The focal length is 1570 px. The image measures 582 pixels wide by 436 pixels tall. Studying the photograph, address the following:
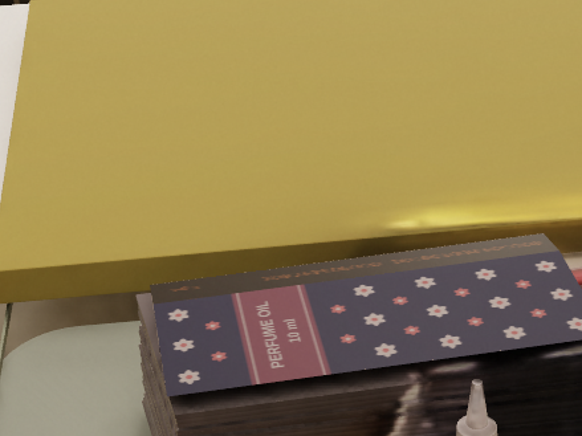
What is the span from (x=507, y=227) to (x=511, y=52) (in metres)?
0.193

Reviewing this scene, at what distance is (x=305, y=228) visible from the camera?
2.514 feet

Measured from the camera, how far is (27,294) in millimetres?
756

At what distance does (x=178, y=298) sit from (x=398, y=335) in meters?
0.090

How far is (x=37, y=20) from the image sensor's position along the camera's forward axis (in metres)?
0.999

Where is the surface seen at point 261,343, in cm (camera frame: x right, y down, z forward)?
(-1.1, 4.7, 58.9)

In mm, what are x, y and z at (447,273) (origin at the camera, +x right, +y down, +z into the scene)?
(62, 22, 623)

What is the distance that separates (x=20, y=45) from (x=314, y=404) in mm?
511

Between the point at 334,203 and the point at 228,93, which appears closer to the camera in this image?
the point at 334,203

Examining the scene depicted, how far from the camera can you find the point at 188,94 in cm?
89.7

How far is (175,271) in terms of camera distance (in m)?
0.756

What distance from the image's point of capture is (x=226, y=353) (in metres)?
0.585

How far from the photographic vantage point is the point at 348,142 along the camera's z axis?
2.751 ft

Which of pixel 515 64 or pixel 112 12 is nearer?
pixel 515 64

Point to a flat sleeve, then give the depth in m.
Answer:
[507,281], 0.616 m

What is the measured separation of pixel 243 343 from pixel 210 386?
1.09 inches

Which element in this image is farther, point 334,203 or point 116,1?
point 116,1

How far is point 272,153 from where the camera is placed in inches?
32.79
